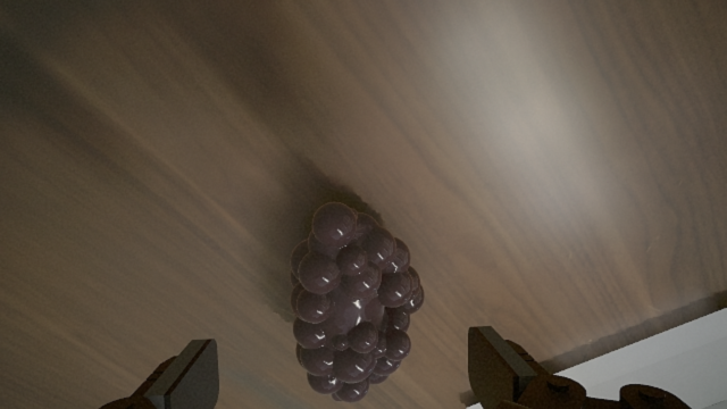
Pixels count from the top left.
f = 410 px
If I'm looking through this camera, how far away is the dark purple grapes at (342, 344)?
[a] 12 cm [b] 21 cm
b
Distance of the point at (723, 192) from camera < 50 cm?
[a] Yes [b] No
a
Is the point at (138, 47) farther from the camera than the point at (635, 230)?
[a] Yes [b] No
b
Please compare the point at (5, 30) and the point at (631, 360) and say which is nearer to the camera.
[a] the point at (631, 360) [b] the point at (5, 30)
b
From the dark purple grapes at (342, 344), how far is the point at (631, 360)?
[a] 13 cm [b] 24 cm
b
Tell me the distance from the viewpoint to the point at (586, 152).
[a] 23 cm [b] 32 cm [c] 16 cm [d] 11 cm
a
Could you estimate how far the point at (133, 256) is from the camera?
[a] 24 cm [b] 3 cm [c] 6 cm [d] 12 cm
a
